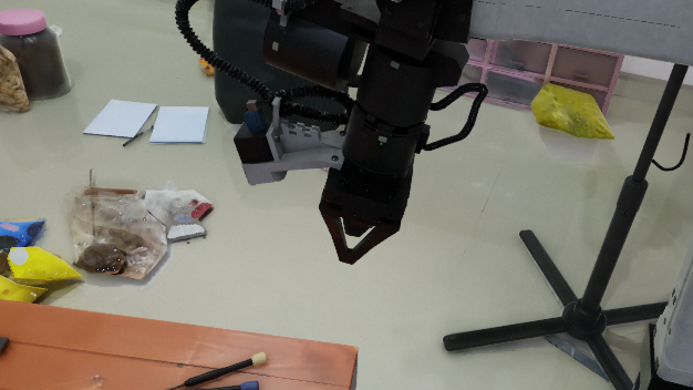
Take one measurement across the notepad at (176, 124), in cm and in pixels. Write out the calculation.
True size ≈ 15.3 cm
Edges: (155, 124), (205, 124)
Size in pixels = 205 - 155 = 50 px
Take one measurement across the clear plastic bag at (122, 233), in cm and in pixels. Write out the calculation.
True size ≈ 21.9 cm
Edges: (70, 233), (165, 233)
Size in pixels = 165 - 70 = 95 px
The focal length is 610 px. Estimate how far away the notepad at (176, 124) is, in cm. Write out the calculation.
Distance from the camera = focal length * true size / size in pixels = 610 * 15.3 / 50 = 186.7 cm
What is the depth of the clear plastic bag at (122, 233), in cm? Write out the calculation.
Distance from the camera = focal length * true size / size in pixels = 610 * 21.9 / 95 = 140.6 cm
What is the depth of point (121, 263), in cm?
136.1
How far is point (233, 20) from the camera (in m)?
1.758
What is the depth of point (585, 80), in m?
2.066
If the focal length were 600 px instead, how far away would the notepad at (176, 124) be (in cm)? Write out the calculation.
Distance from the camera = focal length * true size / size in pixels = 600 * 15.3 / 50 = 183.6 cm
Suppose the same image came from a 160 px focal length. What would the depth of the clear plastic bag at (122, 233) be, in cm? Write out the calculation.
Distance from the camera = focal length * true size / size in pixels = 160 * 21.9 / 95 = 36.9 cm
